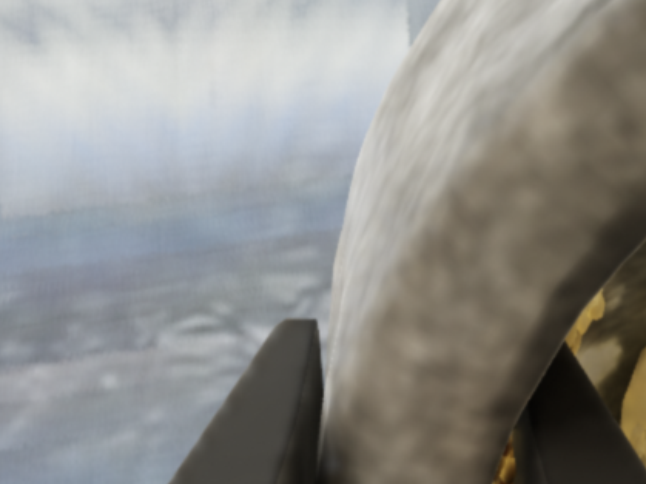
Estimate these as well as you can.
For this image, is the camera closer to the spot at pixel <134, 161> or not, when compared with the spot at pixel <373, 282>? No
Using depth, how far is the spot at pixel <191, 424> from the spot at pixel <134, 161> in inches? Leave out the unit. 4.2
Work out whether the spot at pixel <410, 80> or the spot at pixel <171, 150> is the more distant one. spot at pixel <171, 150>
